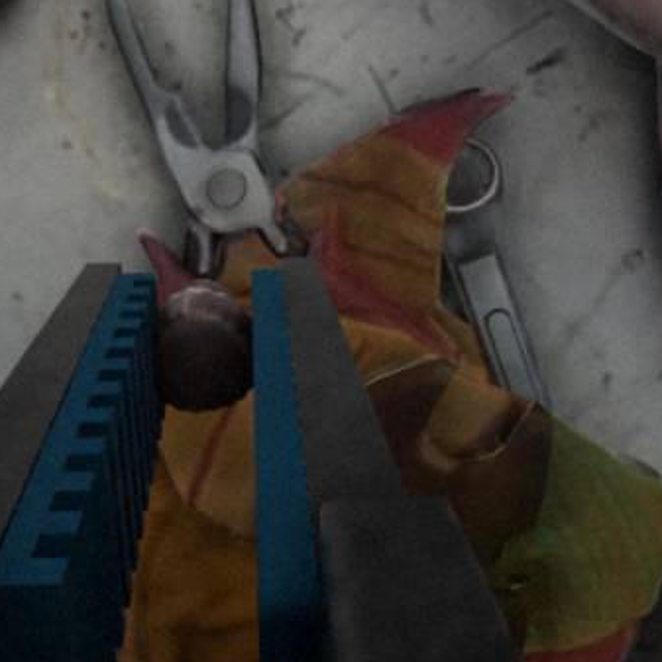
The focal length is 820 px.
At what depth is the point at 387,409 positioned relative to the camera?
0.139 metres

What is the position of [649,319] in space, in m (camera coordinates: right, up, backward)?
(0.071, 0.003, -0.195)

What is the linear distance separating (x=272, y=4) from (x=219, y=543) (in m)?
0.111

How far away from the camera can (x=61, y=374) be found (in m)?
0.060

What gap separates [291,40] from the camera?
0.174m

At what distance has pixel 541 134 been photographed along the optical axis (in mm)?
184

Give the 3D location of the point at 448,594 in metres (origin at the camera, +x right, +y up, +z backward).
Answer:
(0.004, -0.010, -0.032)

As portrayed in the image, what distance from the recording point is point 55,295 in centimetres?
18.0

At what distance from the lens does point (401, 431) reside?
0.142 m

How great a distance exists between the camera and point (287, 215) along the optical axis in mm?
173

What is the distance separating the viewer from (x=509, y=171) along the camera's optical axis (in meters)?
0.185
